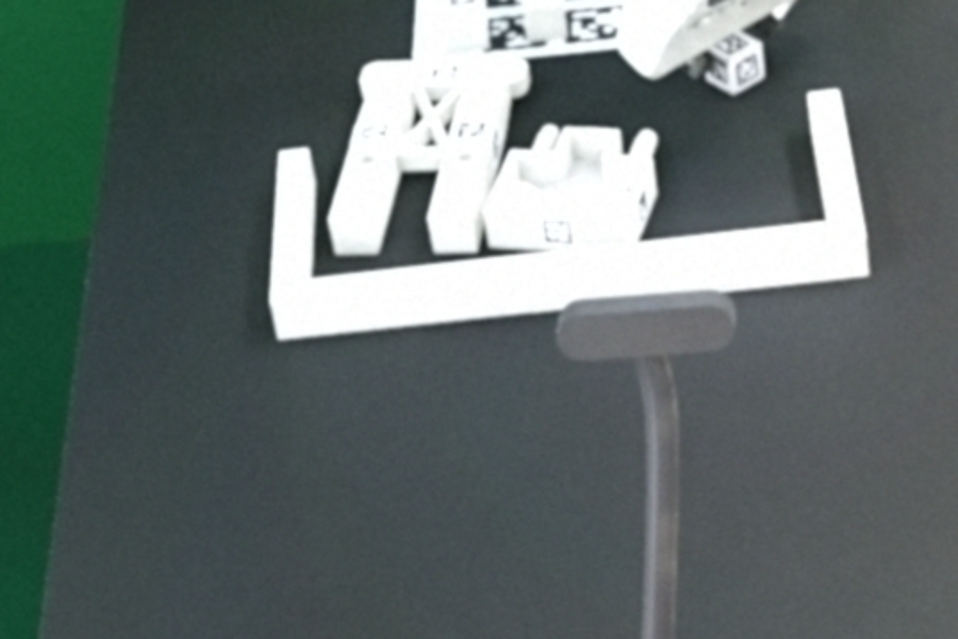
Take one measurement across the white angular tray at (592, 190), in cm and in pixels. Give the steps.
Real size ≈ 11.1 cm
Opposite edges: (494, 187), (656, 193)
Apparent size = √((656 − 494)² + (193 − 187)²) = 162 px
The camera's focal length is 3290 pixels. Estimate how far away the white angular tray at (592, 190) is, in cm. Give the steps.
Depth = focal length × real size / apparent size = 3290 × 11.1 / 162 = 225.4 cm
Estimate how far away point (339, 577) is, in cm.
202.9
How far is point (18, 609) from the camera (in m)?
3.144
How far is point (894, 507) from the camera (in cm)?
197.5
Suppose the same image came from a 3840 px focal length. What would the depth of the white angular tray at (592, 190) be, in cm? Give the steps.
Depth = focal length × real size / apparent size = 3840 × 11.1 / 162 = 263.1 cm
